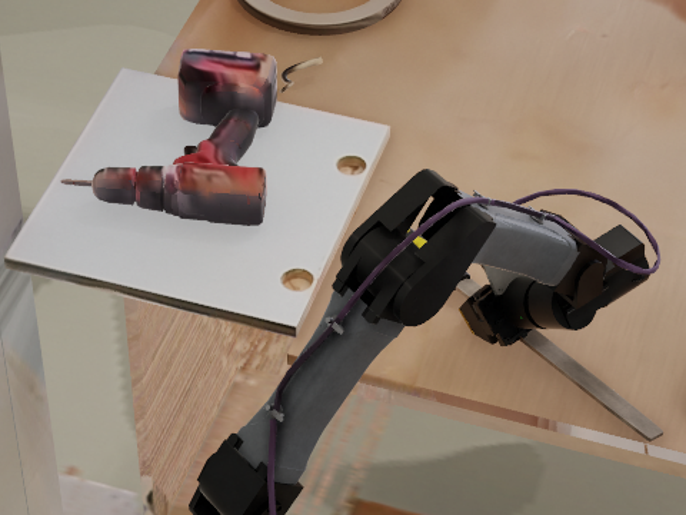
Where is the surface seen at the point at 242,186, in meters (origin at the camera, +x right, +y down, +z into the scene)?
(-0.115, -0.081, 2.360)

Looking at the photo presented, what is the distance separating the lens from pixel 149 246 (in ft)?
7.781

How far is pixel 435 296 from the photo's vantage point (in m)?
1.919

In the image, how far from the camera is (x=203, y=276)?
7.671 feet

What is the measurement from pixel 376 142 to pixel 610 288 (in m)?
0.452

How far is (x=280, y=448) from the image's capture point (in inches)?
76.76

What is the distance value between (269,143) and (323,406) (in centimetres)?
61.9

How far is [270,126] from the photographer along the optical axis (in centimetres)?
252.3

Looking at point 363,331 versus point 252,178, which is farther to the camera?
point 252,178

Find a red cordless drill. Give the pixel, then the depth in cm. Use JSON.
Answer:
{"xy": [229, 80], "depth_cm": 245.9}

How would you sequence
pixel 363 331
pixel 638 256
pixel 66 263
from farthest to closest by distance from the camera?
pixel 66 263 > pixel 638 256 > pixel 363 331

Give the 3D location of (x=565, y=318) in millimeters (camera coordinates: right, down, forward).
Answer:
(231, 63, 2142)

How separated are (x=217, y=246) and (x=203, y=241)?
0.019 metres

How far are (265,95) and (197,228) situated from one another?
192mm

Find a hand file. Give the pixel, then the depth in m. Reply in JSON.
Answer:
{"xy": [579, 379], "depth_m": 2.227}

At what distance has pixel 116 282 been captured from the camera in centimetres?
233.0

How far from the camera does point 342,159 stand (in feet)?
8.156

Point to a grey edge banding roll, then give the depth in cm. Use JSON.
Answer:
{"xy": [378, 9], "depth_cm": 269.2}

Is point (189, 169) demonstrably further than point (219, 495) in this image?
Yes

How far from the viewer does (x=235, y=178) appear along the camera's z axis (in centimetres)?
236.8
